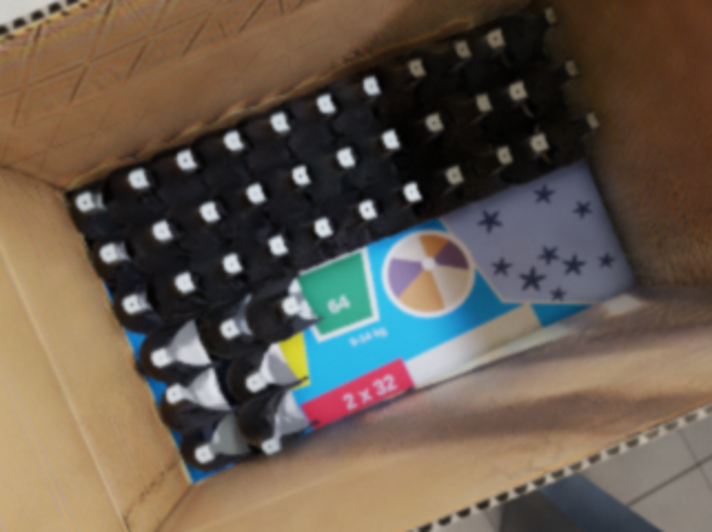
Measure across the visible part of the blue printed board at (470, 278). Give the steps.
Real size ≈ 31.1 cm
Edge pixels: (286, 359), (609, 219)
Size in pixels = √((609 - 286)² + (359 - 219)²) = 352 px
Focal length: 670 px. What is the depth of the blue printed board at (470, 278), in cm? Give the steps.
Depth = focal length · real size / size in pixels = 670 · 31.1 / 352 = 59.2 cm
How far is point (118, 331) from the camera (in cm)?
57.6
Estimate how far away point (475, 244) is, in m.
0.591
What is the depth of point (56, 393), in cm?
42.0
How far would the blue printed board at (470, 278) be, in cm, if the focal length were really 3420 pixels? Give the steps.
Depth = focal length · real size / size in pixels = 3420 · 31.1 / 352 = 302.2 cm
